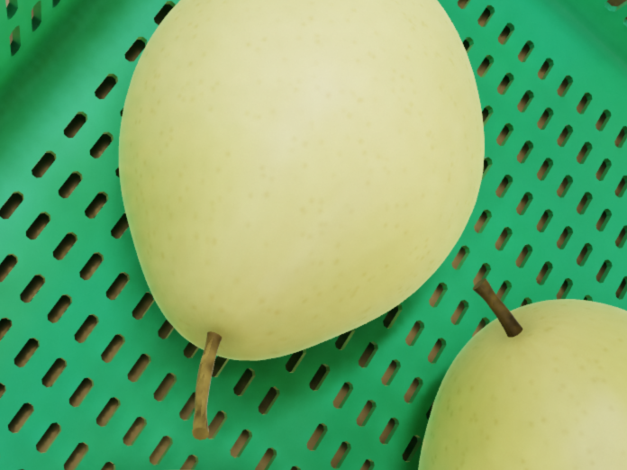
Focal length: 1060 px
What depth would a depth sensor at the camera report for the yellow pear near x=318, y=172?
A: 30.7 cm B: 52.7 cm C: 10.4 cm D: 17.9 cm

D

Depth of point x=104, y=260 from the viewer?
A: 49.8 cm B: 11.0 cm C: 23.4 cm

C

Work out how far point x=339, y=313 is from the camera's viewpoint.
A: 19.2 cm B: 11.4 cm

A

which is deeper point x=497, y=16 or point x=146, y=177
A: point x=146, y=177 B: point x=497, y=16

B

